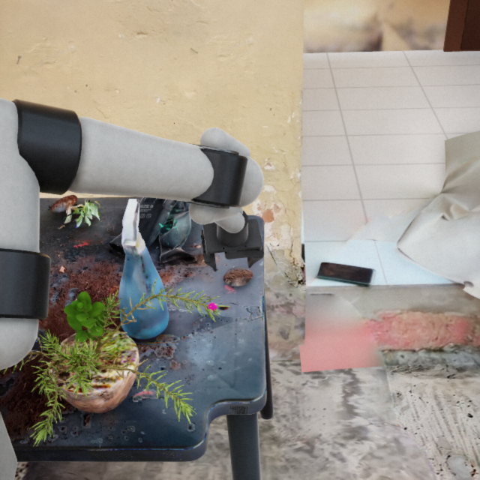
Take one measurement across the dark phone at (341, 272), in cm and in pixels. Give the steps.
Physical size: about 16.1 cm
Edge pixels: (318, 269), (372, 277)
Size in the image = sqrt((372 - 318)^2 + (277 - 269)^2) = 55 px
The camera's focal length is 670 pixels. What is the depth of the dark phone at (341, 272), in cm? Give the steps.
Distance = focal length * physical size / size in the image = 670 * 16.1 / 55 = 196.1 cm
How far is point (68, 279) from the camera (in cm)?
135.4
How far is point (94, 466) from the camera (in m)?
1.840
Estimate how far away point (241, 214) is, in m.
1.180
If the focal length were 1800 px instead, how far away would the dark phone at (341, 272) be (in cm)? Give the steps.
Distance = focal length * physical size / size in the image = 1800 * 16.1 / 55 = 526.9 cm
